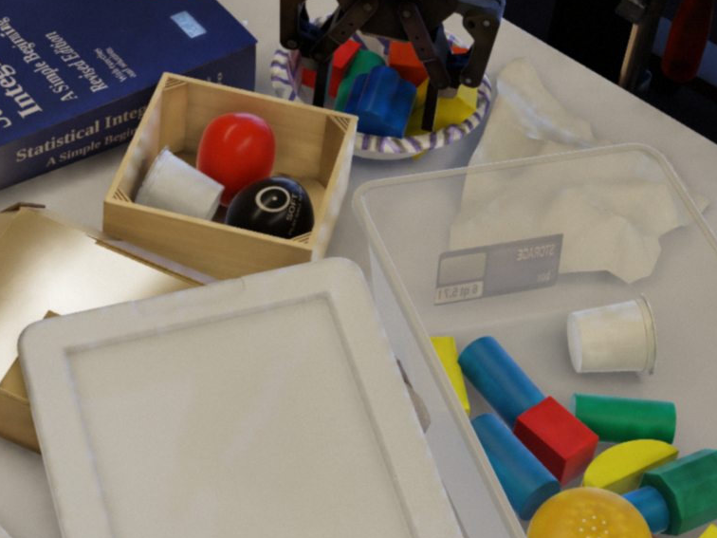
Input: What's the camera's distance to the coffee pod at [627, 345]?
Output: 125 cm
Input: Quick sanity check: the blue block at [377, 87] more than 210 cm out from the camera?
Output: no
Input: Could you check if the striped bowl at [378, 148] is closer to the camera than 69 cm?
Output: no
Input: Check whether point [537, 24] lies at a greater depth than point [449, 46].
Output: yes
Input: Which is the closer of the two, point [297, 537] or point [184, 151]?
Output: point [297, 537]
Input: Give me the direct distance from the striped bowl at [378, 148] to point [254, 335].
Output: 22 cm
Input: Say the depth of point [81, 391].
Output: 115 cm
